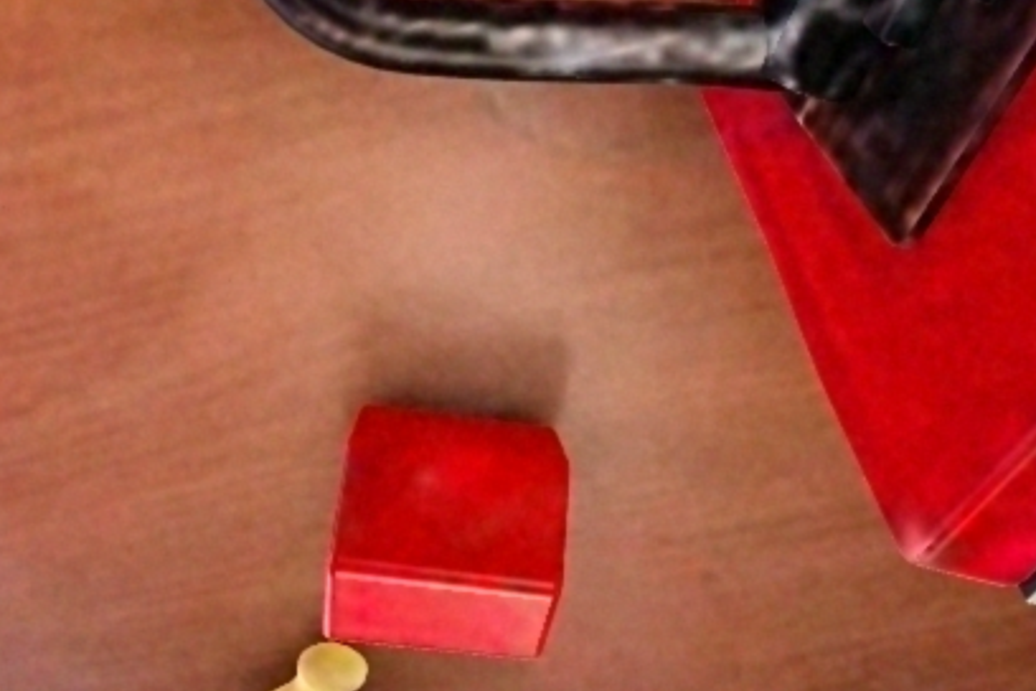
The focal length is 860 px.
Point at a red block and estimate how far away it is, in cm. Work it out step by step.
Location: (412, 547)
Edges: (436, 650), (463, 416)
Size in the image = sqrt((463 - 436)^2 + (650 - 416)^2) = 236 px
True size: about 4.0 cm
Depth = focal length * true size / size in the image = 860 * 4.0 / 236 = 14.6 cm
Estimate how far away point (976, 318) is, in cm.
5.9
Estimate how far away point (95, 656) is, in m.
0.221
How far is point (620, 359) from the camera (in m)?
0.160
